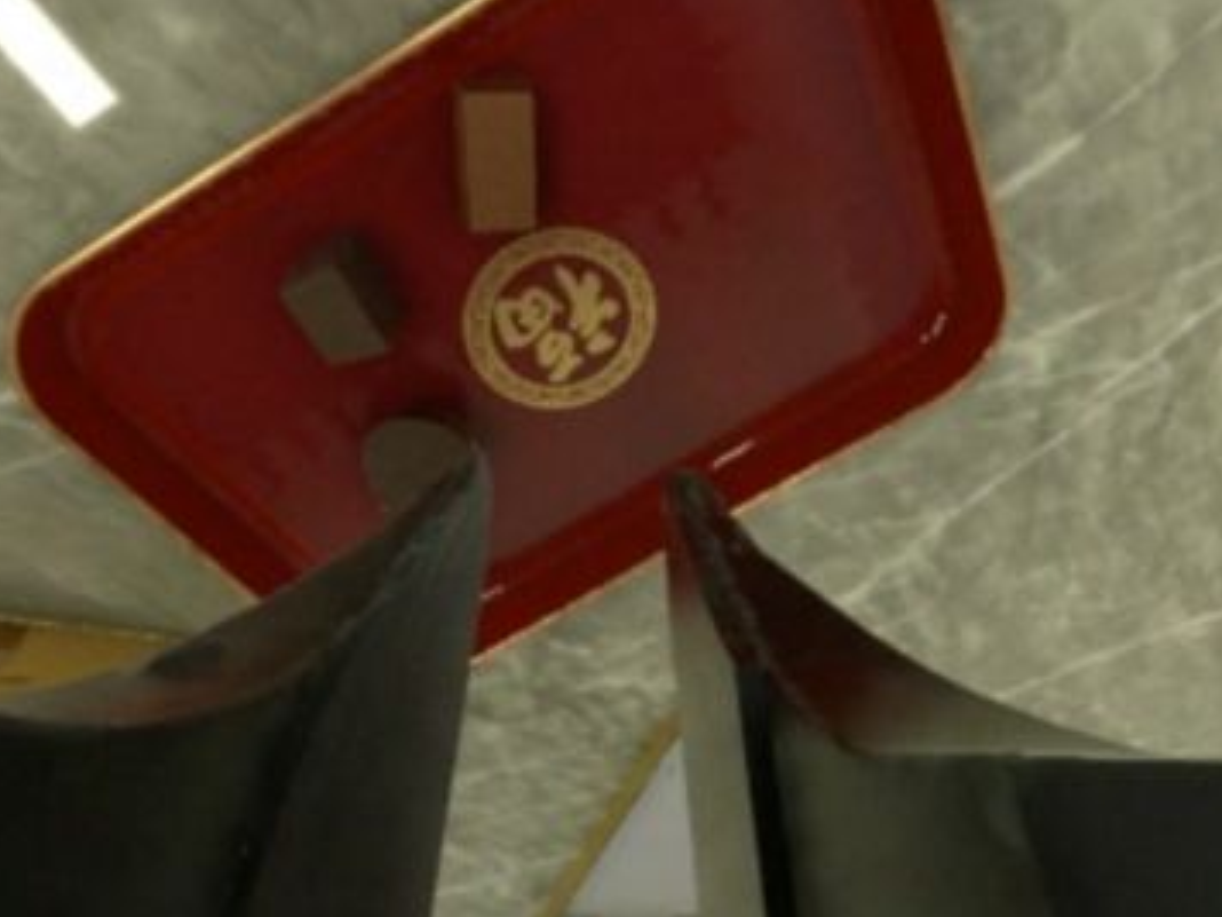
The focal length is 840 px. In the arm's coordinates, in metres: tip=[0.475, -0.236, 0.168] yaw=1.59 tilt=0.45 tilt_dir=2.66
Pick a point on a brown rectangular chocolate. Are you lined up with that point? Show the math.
Brown rectangular chocolate: at (506, 145)
Spot straight below the gripper: (497, 237)
Gap right in the picture ≈ 0.003 m
Gap up in the picture ≈ 0.027 m
Picture right, in the arm's axes = (cos(yaw), sin(yaw)) = (cos(1.59), sin(1.59)) = (-0.019, 1.000)
Picture up, in the arm's axes = (-sin(yaw), cos(yaw)) = (-1.000, -0.019)
Move = gap right × picture right + gap up × picture up = 0.003 × (-0.019, 1.000) + 0.027 × (-1.000, -0.019) = (-0.027, 0.002) m
New position = tip + move = (0.475, -0.236) + (-0.027, 0.002) = (0.448, -0.234) m
Distance to move = √((-0.027)² + 0.002²) = 0.027 m
Lined up (within 0.02 m)? 0.027 ≥ 0.02, so no
